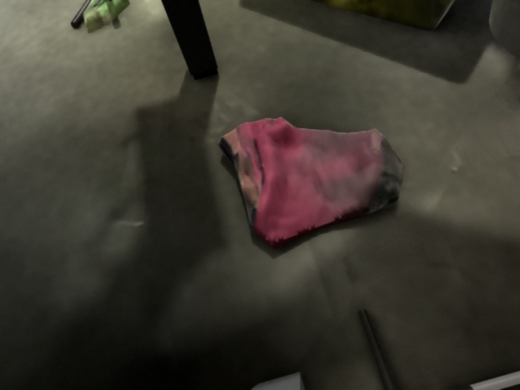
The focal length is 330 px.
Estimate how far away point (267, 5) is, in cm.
57.1
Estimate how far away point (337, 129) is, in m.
0.451
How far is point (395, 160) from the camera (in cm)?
37.9
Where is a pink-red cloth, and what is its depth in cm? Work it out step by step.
Pixel: (324, 184)
Edge pixels: (242, 191), (388, 141)
Apparent size = sqrt((388 - 242)**2 + (191 - 141)**2) = 154 px
Physical size ~ 17.5 cm
Distance from the camera = focal length * physical size / apparent size = 330 * 17.5 / 154 = 37.5 cm
